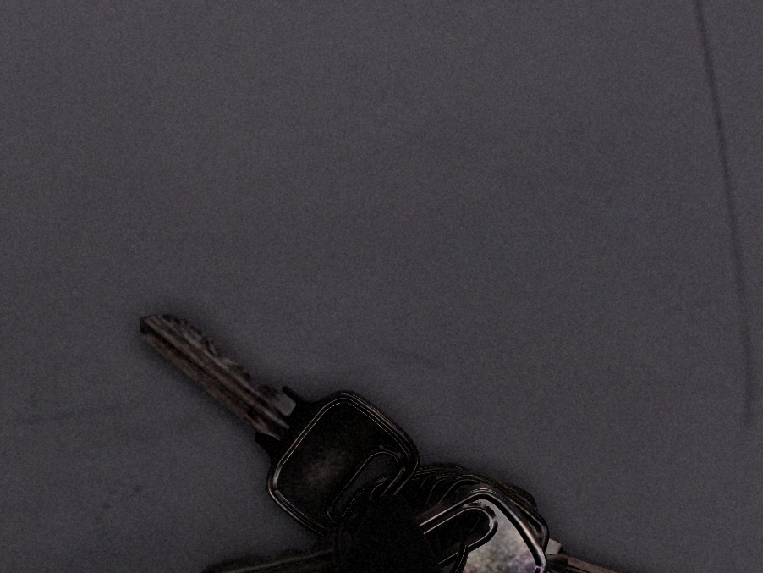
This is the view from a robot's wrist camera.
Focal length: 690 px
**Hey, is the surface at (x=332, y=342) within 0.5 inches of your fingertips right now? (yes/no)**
No

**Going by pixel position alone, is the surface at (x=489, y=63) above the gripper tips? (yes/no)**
Yes.

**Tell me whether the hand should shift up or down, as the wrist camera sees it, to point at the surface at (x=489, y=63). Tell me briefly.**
It has to go up to point at the surface at (x=489, y=63).

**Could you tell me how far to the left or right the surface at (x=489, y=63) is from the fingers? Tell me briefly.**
0.7 inches right or so.

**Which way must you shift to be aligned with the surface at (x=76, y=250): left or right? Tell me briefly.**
My answer: left.

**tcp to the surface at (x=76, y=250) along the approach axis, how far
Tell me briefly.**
1.2 inches ahead.

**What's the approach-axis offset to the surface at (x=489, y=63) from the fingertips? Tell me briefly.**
Around 1.9 inches to go.

